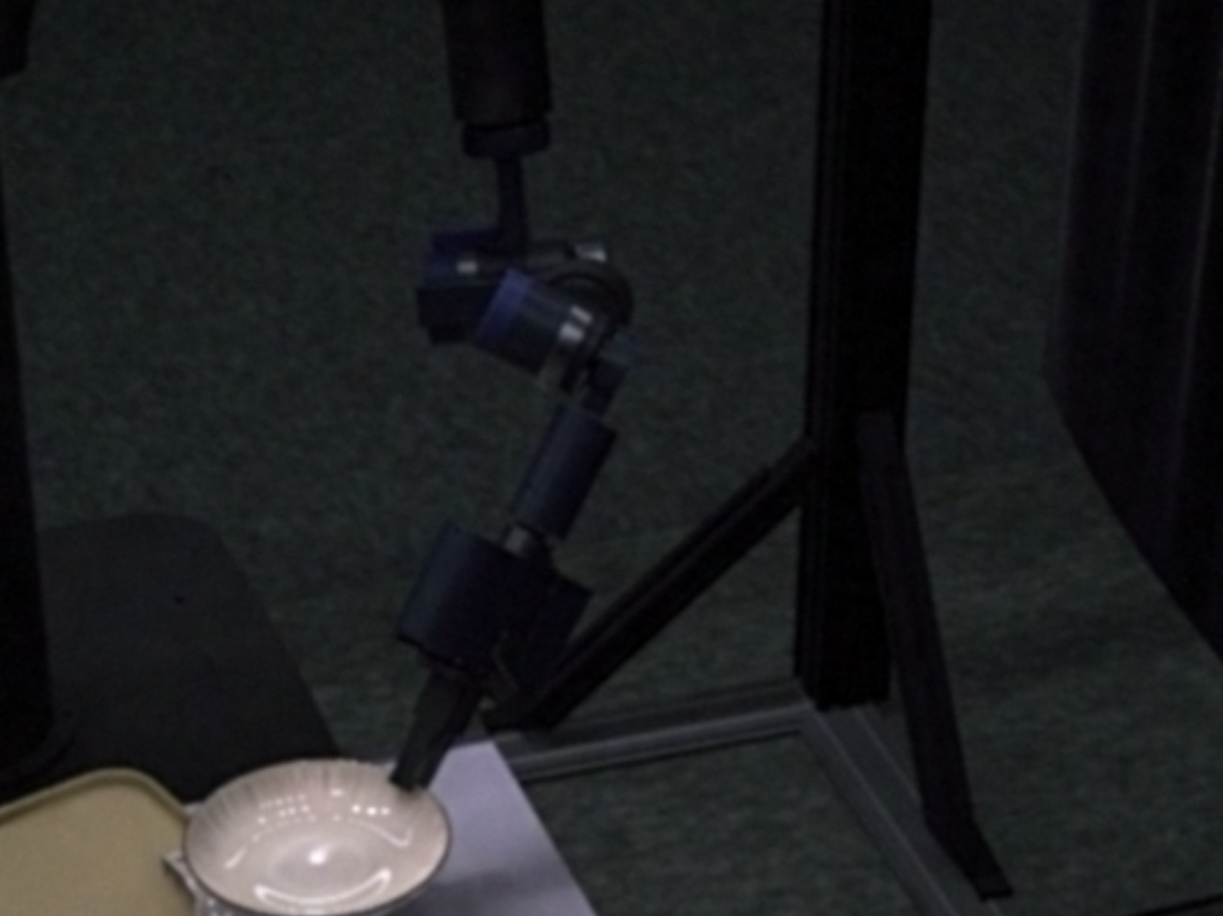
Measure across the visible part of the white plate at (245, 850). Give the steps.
True size: about 17.9 cm
Edges: (182, 844), (449, 844)
Apparent size = 449 - 182 = 267 px
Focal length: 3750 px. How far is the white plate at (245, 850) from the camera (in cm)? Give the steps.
Distance = focal length * true size / apparent size = 3750 * 17.9 / 267 = 251.4 cm
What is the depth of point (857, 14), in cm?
337.6
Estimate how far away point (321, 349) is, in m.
4.460
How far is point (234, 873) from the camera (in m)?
2.523
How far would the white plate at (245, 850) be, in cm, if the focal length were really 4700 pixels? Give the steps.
Distance = focal length * true size / apparent size = 4700 * 17.9 / 267 = 315.1 cm
